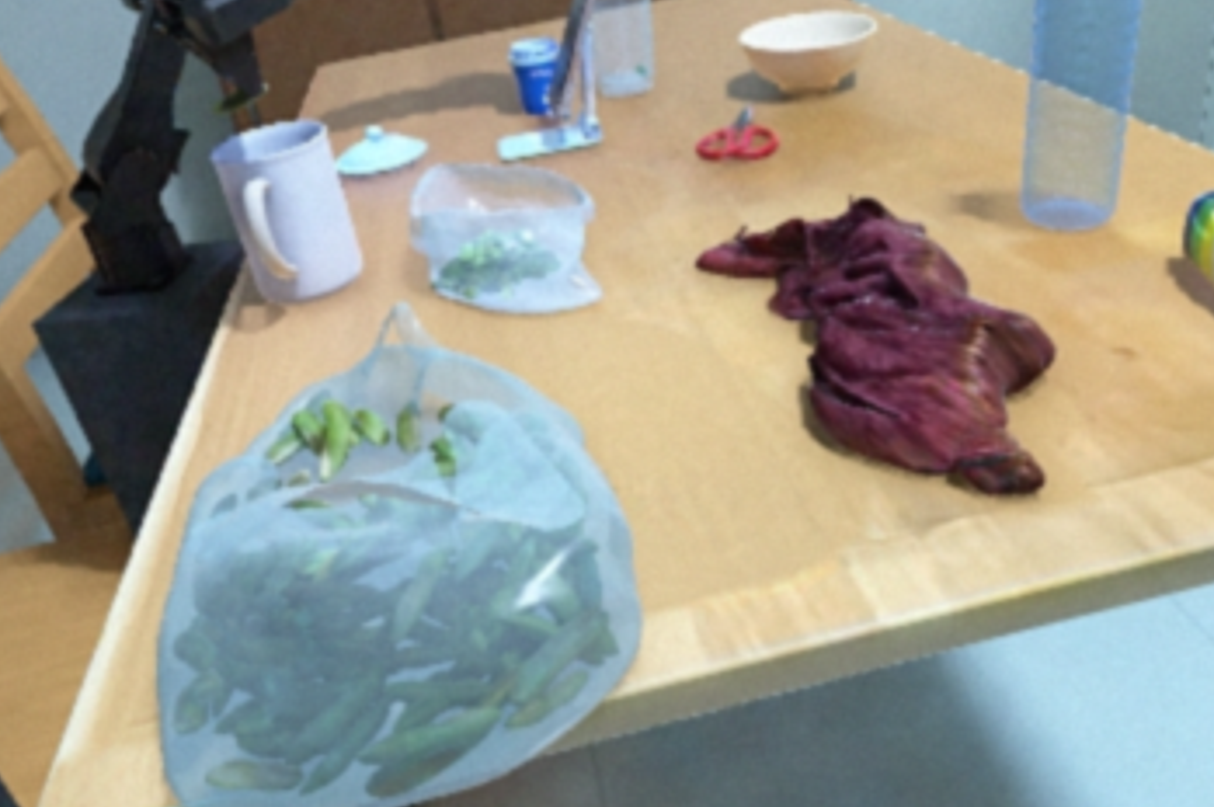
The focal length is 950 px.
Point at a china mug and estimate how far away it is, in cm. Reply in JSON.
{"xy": [300, 245], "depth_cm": 73.6}
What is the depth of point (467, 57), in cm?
142.2
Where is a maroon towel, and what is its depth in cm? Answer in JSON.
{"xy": [933, 349], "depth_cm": 49.6}
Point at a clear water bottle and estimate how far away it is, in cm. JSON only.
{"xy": [1055, 182], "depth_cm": 66.0}
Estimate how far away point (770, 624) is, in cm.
41.1
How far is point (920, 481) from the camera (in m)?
0.474
